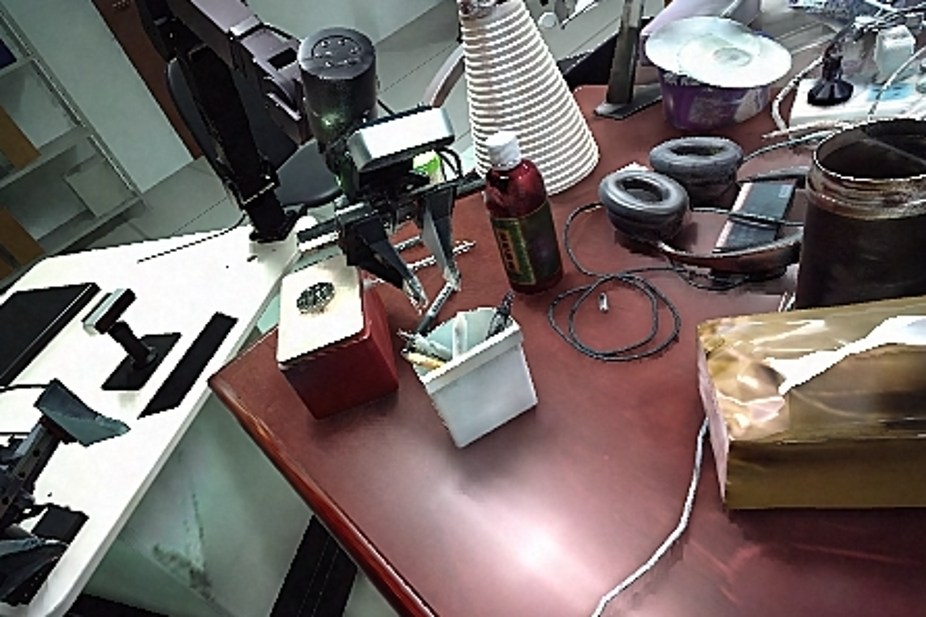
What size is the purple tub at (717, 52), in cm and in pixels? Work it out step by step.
Real size ≈ 13.2 cm
Edge pixels: (707, 16), (737, 122)
Size in the image = √((737 − 707)² + (122 − 16)²) = 110 px
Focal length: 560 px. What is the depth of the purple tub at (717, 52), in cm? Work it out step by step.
Depth = focal length × real size ÷ size in the image = 560 × 13.2 ÷ 110 = 67.2 cm
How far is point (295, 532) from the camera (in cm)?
109.0
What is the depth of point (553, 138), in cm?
69.1
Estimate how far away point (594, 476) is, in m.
0.424
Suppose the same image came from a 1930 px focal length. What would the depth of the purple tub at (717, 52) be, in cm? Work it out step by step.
Depth = focal length × real size ÷ size in the image = 1930 × 13.2 ÷ 110 = 231.6 cm
